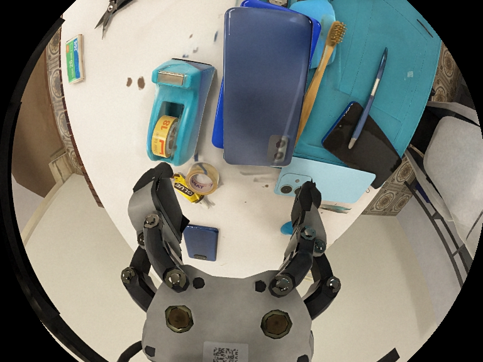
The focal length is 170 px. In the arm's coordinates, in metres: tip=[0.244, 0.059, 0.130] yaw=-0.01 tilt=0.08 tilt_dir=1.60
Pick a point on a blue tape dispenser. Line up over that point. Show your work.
Blue tape dispenser: at (175, 136)
Going straight down, the gripper lands at: (239, 146)
Error right in the image ~ -0.059 m
Error up in the image ~ 0.020 m
Image right, in the arm's axes = (cos(yaw), sin(yaw)) = (cos(-0.01), sin(-0.01)) = (1.000, -0.010)
Image up, in the arm's axes = (-sin(yaw), cos(yaw)) = (0.010, 1.000)
Move = error right * image right + error up * image up = -0.059 * (1.000, -0.010) + 0.020 * (0.010, 1.000) = (-0.059, 0.021) m
Target = tip + move = (0.244, 0.059) + (-0.059, 0.021) = (0.185, 0.080) m
Length of the move = sqrt((-0.059)**2 + 0.021**2) = 0.063 m
Lined up already (within 0.02 m)? 0.063 >= 0.02, so no
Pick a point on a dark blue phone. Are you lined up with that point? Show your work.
Dark blue phone: at (255, 97)
Going straight down, the gripper lands at: (239, 146)
Error right in the image ~ 0.013 m
Error up in the image ~ 0.053 m
Image right, in the arm's axes = (cos(yaw), sin(yaw)) = (cos(-0.01), sin(-0.01)) = (1.000, -0.010)
Image up, in the arm's axes = (-sin(yaw), cos(yaw)) = (0.010, 1.000)
Move = error right * image right + error up * image up = 0.013 * (1.000, -0.010) + 0.053 * (0.010, 1.000) = (0.014, 0.053) m
Target = tip + move = (0.244, 0.059) + (0.014, 0.053) = (0.258, 0.112) m
Length of the move = sqrt(0.014**2 + 0.053**2) = 0.055 m
Lined up (within 0.02 m)? 0.055 >= 0.02, so no
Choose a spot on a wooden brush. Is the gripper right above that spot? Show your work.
Wooden brush: at (333, 39)
Going straight down, the gripper lands at: (239, 146)
Error right in the image ~ 0.087 m
Error up in the image ~ 0.124 m
Image right, in the arm's axes = (cos(yaw), sin(yaw)) = (cos(-0.01), sin(-0.01)) = (1.000, -0.010)
Image up, in the arm's axes = (-sin(yaw), cos(yaw)) = (0.010, 1.000)
Move = error right * image right + error up * image up = 0.087 * (1.000, -0.010) + 0.124 * (0.010, 1.000) = (0.088, 0.123) m
Target = tip + move = (0.244, 0.059) + (0.088, 0.123) = (0.332, 0.182) m
Length of the move = sqrt(0.088**2 + 0.123**2) = 0.151 m
Lined up (within 0.02 m)? 0.151 >= 0.02, so no
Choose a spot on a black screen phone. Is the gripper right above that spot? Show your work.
Black screen phone: at (368, 158)
Going straight down, the gripper lands at: (239, 146)
Error right in the image ~ 0.188 m
Error up in the image ~ -0.013 m
Image right, in the arm's axes = (cos(yaw), sin(yaw)) = (cos(-0.01), sin(-0.01)) = (1.000, -0.010)
Image up, in the arm's axes = (-sin(yaw), cos(yaw)) = (0.010, 1.000)
Move = error right * image right + error up * image up = 0.188 * (1.000, -0.010) + (-0.013) * (0.010, 1.000) = (0.188, -0.015) m
Target = tip + move = (0.244, 0.059) + (0.188, -0.015) = (0.432, 0.044) m
Length of the move = sqrt(0.188**2 + (-0.015)**2) = 0.189 m
Lined up (within 0.02 m)? 0.189 >= 0.02, so no
